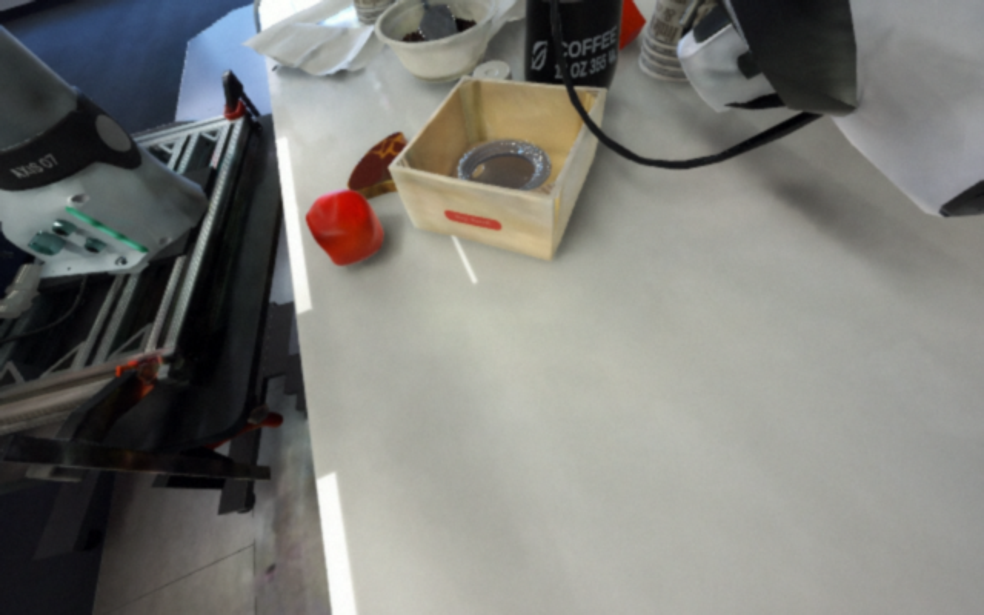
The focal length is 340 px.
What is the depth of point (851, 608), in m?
0.157
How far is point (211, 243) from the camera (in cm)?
43.4
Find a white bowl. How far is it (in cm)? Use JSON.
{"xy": [472, 43], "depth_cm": 39.4}
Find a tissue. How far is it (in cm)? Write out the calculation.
Location: (329, 43)
Opposite edges: (261, 47), (379, 50)
Size in pixels = √((379 − 261)² + (50 − 47)²) = 118 px
Physical size ≈ 17.6 cm
Distance from the camera = focal length × physical size ÷ size in pixels = 340 × 17.6 ÷ 118 = 50.7 cm
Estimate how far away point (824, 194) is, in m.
0.272
